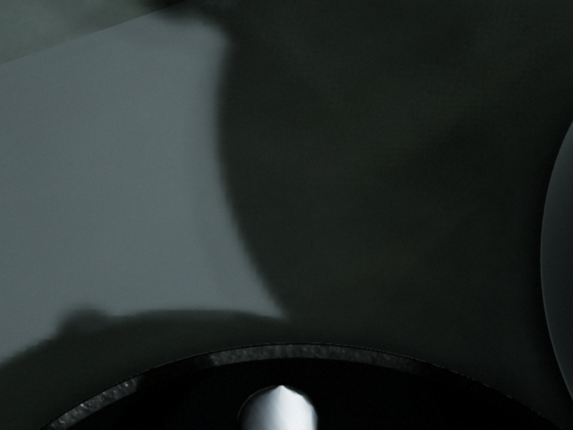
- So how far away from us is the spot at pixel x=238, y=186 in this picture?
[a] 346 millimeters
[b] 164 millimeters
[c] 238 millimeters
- c
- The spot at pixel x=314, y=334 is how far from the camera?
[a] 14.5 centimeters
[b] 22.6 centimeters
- b
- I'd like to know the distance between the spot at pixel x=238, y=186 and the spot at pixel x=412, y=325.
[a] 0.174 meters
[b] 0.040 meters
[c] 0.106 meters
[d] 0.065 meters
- d
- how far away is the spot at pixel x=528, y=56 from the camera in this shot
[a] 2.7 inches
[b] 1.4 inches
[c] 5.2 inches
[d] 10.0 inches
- d
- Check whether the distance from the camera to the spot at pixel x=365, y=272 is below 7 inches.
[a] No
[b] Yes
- a
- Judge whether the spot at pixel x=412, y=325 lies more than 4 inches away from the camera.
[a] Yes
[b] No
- a
